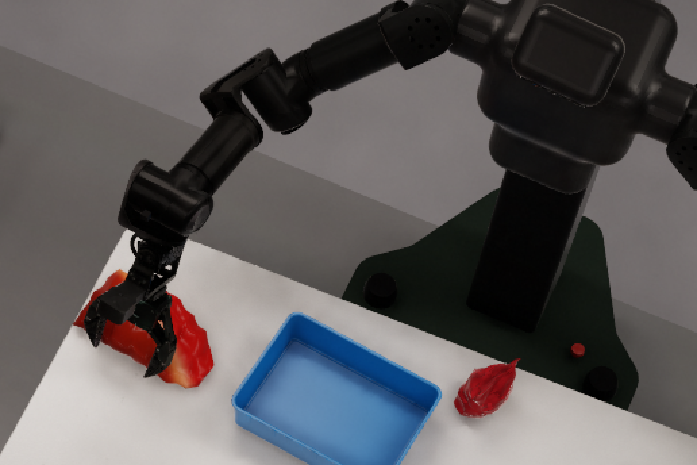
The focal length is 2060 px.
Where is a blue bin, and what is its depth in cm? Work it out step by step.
Position in the image: (308, 383)
Edges: (257, 360), (410, 445)
Span in the image = sqrt((410 - 257)^2 + (445 - 360)^2) = 175 px
Physical span ≈ 29.0 cm
Distance from the camera = focal length * physical span / span in the image = 2060 * 29.0 / 175 = 341.4 cm
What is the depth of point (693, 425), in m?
4.42
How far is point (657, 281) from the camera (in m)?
4.59
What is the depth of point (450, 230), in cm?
420.5
